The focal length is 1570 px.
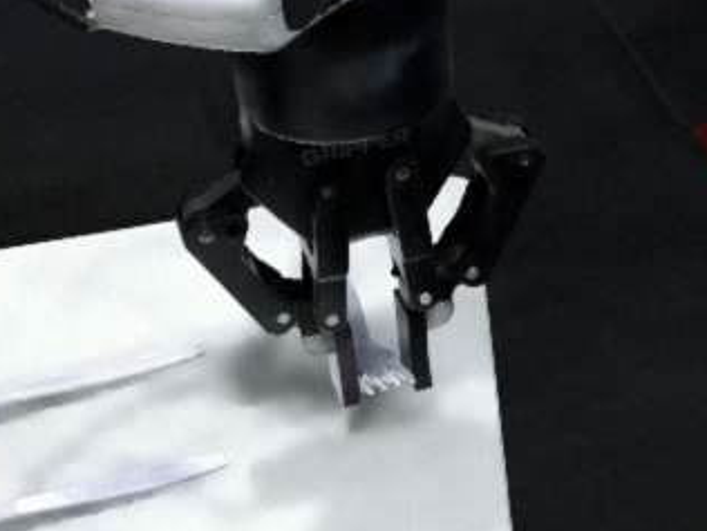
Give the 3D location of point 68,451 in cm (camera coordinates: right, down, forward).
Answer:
(-11.7, 7.6, 63.5)

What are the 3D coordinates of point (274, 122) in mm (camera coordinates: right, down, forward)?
(-26, -47, 523)

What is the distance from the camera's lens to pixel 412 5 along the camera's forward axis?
0.50 meters

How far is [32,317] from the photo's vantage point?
71.7cm

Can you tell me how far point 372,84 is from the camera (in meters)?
0.51

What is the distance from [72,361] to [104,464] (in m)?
0.07

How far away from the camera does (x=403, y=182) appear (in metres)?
0.55

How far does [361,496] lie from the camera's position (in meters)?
0.59

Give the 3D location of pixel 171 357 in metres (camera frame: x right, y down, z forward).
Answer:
(-0.079, 0.040, 0.675)

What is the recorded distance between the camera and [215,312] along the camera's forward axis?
70.4 centimetres

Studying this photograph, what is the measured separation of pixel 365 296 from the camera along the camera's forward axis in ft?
2.30

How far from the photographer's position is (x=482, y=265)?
1.920 feet

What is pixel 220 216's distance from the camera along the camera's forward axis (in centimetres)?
54.8

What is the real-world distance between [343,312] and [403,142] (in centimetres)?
6.9
